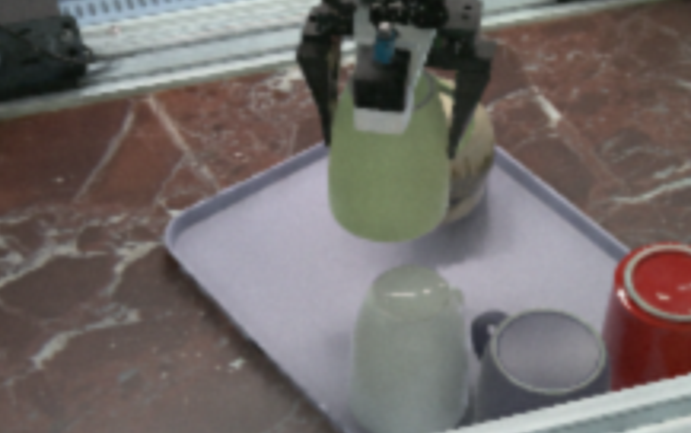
### i need the depth for point (501,230)
Tell me briefly.
The image puts point (501,230) at a depth of 1259 millimeters.

### Nearer to camera: point (23,284), or the white mug at (415,326)? Answer in a sentence.
Depth-wise, of point (23,284) and the white mug at (415,326), the nearer is the white mug at (415,326).

### From where this photo was taken, how far away is point (418,313)? Use a full sentence.
The distance from the camera to point (418,313) comes out to 1061 millimeters.

